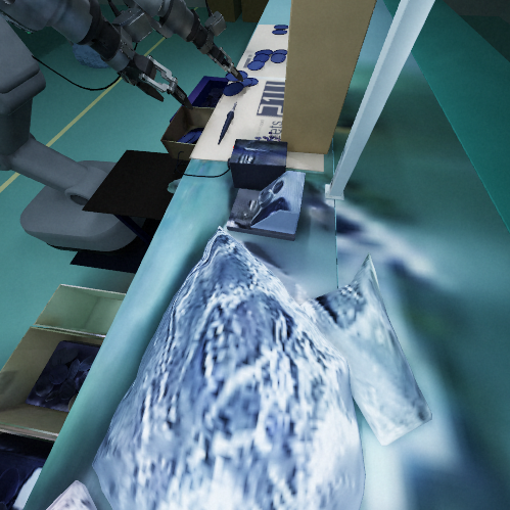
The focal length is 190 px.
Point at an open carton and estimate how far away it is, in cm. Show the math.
Pixel: (62, 305)
Endpoints: (75, 331), (83, 287)
Size in the image = sqrt((83 - 75)**2 + (331 - 287)**2) = 45 px
Actual size ~ 19.5 cm
Distance = focal length * actual size / size in the image = 190 * 19.5 / 45 = 82.3 cm
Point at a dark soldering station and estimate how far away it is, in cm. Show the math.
Pixel: (253, 154)
Endpoints: (227, 163), (286, 166)
Size in the image = sqrt((286 - 227)**2 + (166 - 163)**2) = 59 px
Actual size ~ 12.9 cm
Distance = focal length * actual size / size in the image = 190 * 12.9 / 59 = 41.5 cm
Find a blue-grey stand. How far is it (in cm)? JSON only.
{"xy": [250, 218], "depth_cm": 42.2}
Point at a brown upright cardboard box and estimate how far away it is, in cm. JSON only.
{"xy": [323, 59], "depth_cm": 37.2}
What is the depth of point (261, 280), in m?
0.325
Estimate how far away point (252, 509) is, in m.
0.195
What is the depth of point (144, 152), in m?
1.003
